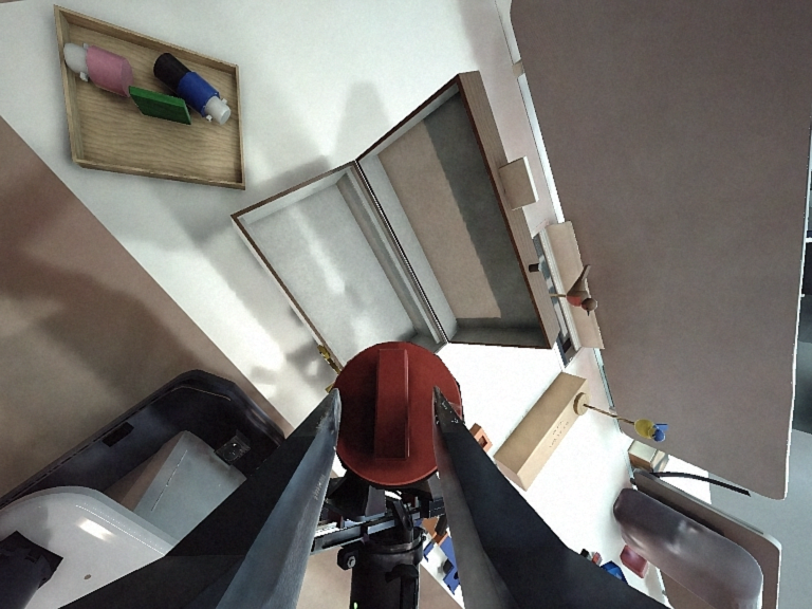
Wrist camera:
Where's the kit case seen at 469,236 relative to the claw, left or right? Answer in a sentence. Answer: With the gripper as reference, the kit case seen at 469,236 sits to the right.
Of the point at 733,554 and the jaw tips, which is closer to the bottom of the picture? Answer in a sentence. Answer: The point at 733,554 is nearer the bottom of the picture than the jaw tips.
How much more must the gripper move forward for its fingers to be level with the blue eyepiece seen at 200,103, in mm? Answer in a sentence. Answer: The remaining forward travel before the fingers are even with the blue eyepiece seen at 200,103 is 267 mm.
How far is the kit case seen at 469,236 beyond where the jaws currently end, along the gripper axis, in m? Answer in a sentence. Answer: Along the gripper's pointing direction, the kit case seen at 469,236 lies ahead of the fingertips by 0.244 m.
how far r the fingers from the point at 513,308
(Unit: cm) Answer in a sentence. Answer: The gap between the jaw tips and the point at 513,308 is about 28.0 cm.
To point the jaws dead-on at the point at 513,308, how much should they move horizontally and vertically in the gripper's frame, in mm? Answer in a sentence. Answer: In the gripper's own frame, pointing the fingers straight at the point at 513,308 calls for a shift of 147 mm to the right and 78 mm down.
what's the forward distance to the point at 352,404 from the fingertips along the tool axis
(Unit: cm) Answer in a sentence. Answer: Depth-wise, along the approach, the point at 352,404 lies in front of the fingers by 0.5 cm.
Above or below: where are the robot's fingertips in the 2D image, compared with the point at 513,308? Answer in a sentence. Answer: In the 2D image, the robot's fingertips are below the point at 513,308.
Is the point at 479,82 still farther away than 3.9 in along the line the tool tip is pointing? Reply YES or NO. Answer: YES
